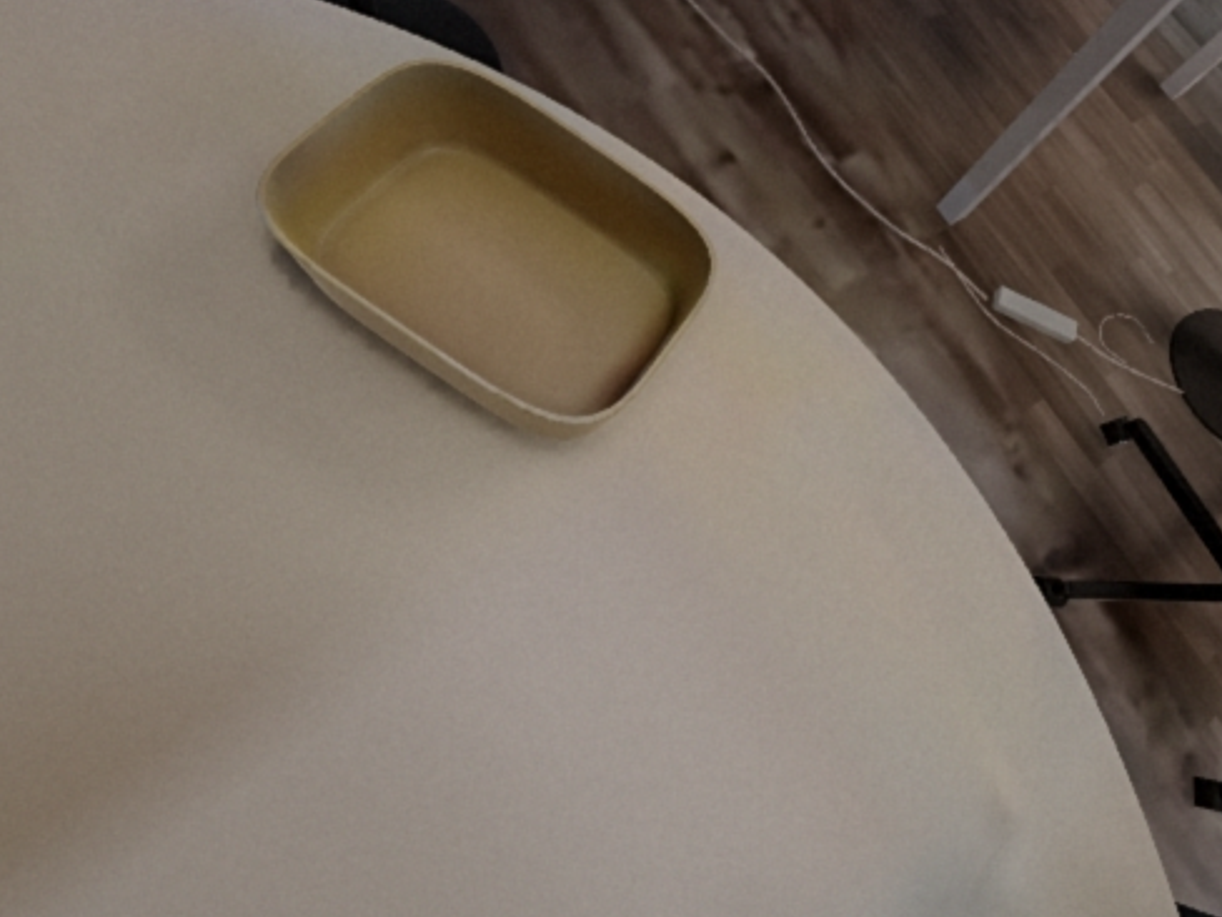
Quick check: width of the yellow shallow dish?
A) 24.7 centimetres
B) 6.1 centimetres
C) 12.3 centimetres
=> C)
Please, the length of the yellow shallow dish?
A) 27.5 centimetres
B) 17.3 centimetres
C) 10.9 centimetres
D) 43.6 centimetres
=> B)
i need the depth for the yellow shallow dish
A) 32.1 centimetres
B) 18.9 centimetres
=> A)
